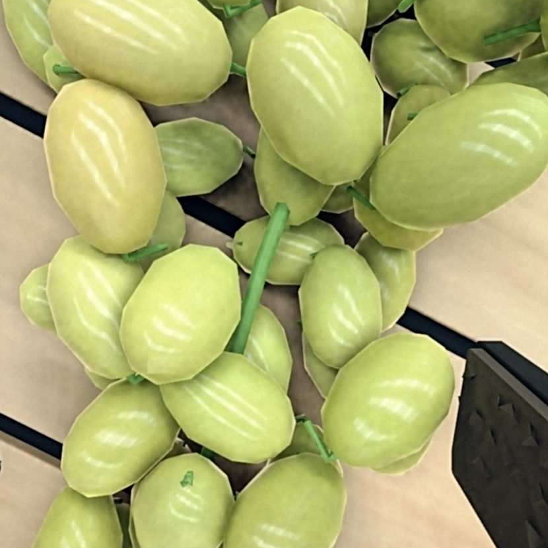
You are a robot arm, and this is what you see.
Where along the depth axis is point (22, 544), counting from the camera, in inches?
4.3 in.
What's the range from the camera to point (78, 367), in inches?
4.3 in.
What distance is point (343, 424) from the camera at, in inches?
2.7 in.
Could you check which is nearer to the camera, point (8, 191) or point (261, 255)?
Point (261, 255).
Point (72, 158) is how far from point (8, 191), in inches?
2.5 in.
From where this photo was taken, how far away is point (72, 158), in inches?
2.4 in.
